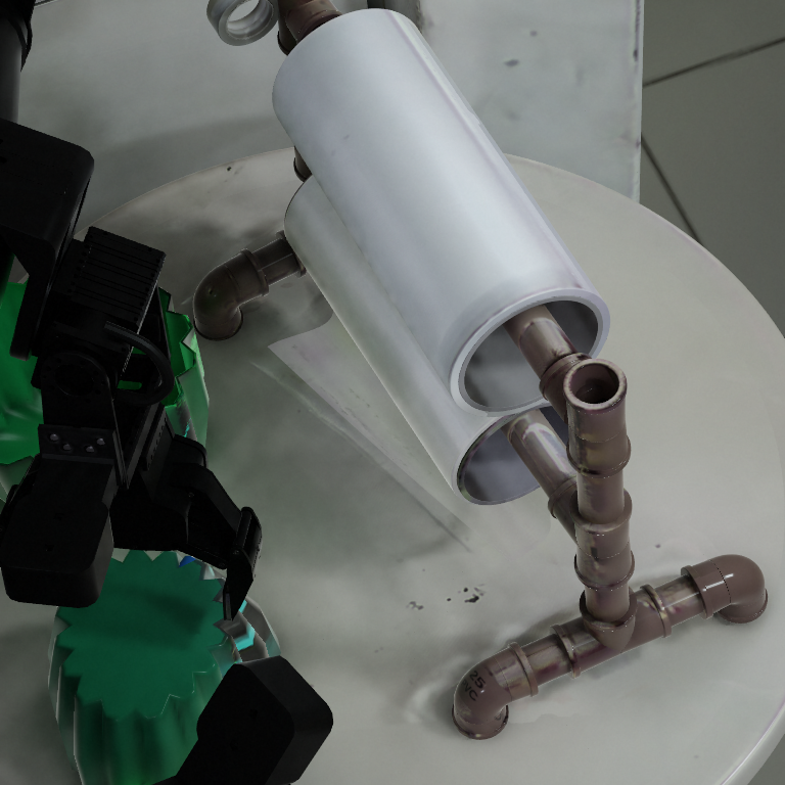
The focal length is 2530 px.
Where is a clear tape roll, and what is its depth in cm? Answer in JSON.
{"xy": [243, 36], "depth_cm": 150.2}
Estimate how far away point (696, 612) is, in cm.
149.6
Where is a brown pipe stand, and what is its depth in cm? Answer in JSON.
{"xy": [559, 471], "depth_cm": 142.3}
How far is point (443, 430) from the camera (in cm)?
146.5
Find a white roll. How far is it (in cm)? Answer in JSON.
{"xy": [398, 114], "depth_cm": 142.3}
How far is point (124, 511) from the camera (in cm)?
134.0
